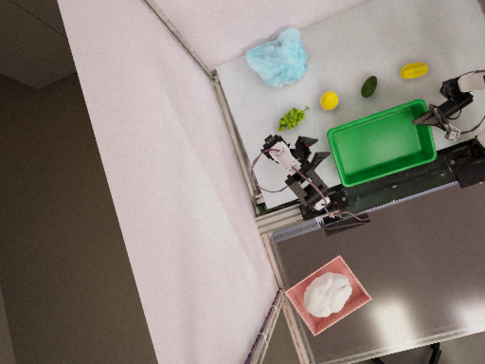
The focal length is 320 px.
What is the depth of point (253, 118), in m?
1.51
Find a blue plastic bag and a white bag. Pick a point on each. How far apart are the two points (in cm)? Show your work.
Blue plastic bag: at (277, 55), depth ≈ 140.8 cm
White bag: at (323, 295), depth ≈ 125.2 cm
Difference across the image ≈ 99.4 cm
Depth difference = 140.8 - 125.2 = 15.6 cm
Distance = sqrt(difference across the image^2 + depth difference^2) = sqrt(99.4^2 + 15.6^2) = 100.6 cm
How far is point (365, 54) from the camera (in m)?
1.43
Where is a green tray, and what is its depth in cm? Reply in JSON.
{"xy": [382, 156], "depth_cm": 135.0}
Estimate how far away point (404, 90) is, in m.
1.37
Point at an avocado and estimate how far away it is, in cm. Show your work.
Position in the image: (367, 90)
Opposite edges: (364, 97), (375, 75)
Apparent size = sqrt((375 - 364)^2 + (97 - 75)^2) = 25 px
Physical size ≈ 10.0 cm
Depth = focal length * physical size / apparent size = 320 * 10.0 / 25 = 128.0 cm
